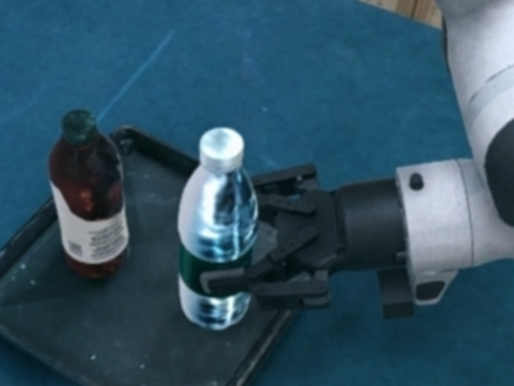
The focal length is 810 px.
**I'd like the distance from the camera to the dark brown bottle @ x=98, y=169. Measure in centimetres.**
69.9 cm

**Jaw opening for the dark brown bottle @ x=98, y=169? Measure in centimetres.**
6.2 cm

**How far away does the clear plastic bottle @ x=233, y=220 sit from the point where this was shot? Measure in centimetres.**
62.9 cm

